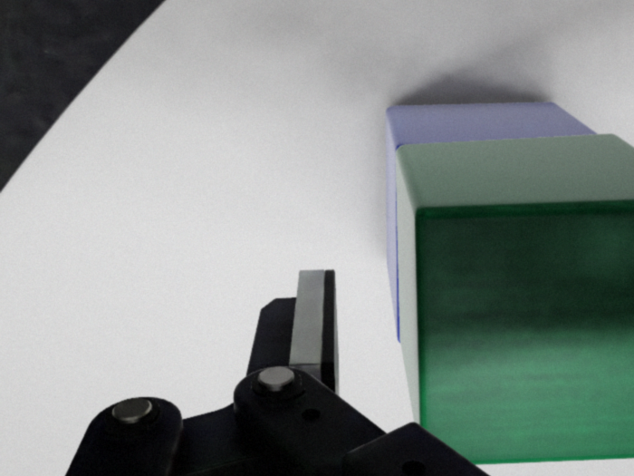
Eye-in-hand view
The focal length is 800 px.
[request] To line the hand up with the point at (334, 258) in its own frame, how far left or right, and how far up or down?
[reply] Aligning the claw with the point at (334, 258) in the gripper's own frame takes 3.9 cm to the left and 2.5 cm down.
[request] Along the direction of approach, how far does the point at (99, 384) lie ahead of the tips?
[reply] Along where the gripper points, the separation between its tips and the point at (99, 384) is 6.9 cm.
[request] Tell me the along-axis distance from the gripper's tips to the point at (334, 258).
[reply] The forward offset of the point at (334, 258) from the gripper's fingertips along the gripper's pointing direction is 7.0 cm.
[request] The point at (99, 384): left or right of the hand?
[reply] To reach the point at (99, 384), the hand has to go left.
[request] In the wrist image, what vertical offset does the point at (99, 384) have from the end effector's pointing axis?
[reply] Relative to where the jaws point in the wrist view, the point at (99, 384) is 6.6 cm down.
